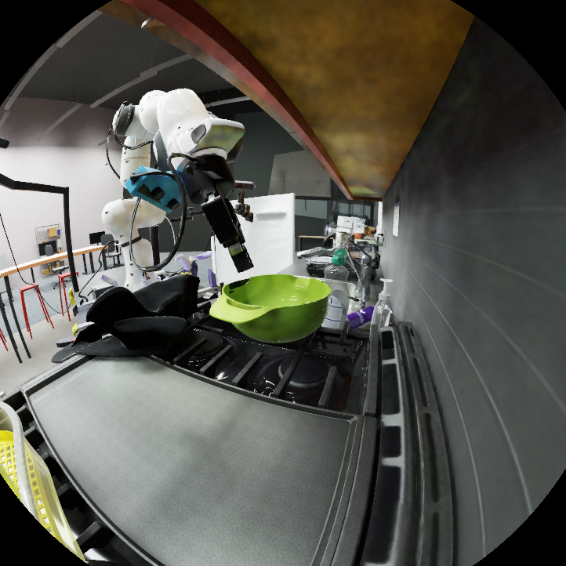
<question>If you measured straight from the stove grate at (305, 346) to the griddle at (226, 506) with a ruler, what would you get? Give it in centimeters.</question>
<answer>27.0</answer>
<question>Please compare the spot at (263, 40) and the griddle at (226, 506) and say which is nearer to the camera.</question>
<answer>griddle at (226, 506)</answer>
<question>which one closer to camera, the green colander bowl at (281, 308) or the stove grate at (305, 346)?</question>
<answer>green colander bowl</answer>
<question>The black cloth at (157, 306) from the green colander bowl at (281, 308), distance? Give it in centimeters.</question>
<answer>21.4</answer>
